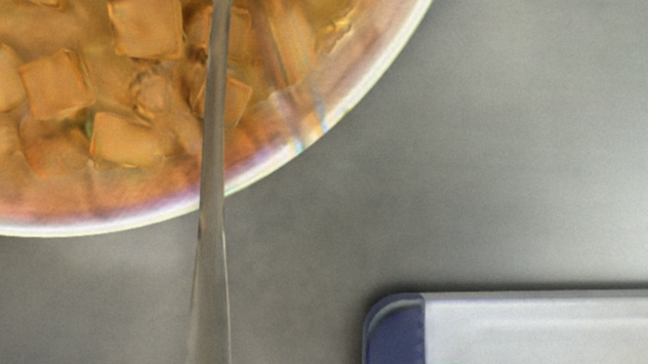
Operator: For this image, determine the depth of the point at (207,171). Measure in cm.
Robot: 16.1 centimetres from the camera.
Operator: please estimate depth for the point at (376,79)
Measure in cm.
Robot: The camera is 16.6 centimetres from the point at (376,79).
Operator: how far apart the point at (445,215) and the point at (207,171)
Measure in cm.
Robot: Roughly 10.2 centimetres in a straight line.
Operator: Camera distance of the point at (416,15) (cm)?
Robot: Roughly 16.5 centimetres.
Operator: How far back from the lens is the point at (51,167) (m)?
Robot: 0.169 metres.
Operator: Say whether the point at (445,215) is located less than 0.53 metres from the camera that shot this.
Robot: yes
